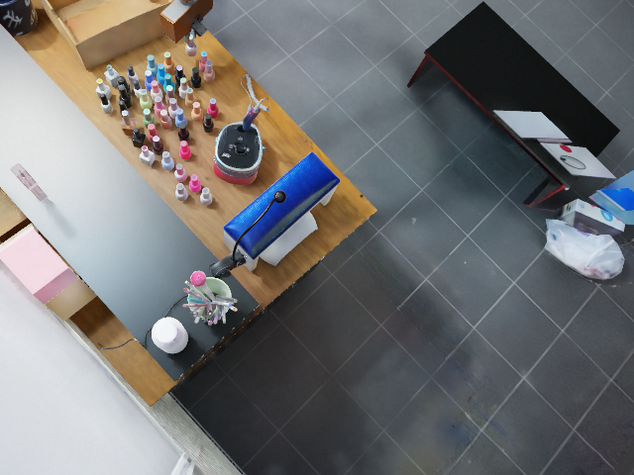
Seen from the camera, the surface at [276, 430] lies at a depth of 215cm.
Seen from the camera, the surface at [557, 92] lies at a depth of 251cm.
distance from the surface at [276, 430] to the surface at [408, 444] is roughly 56cm
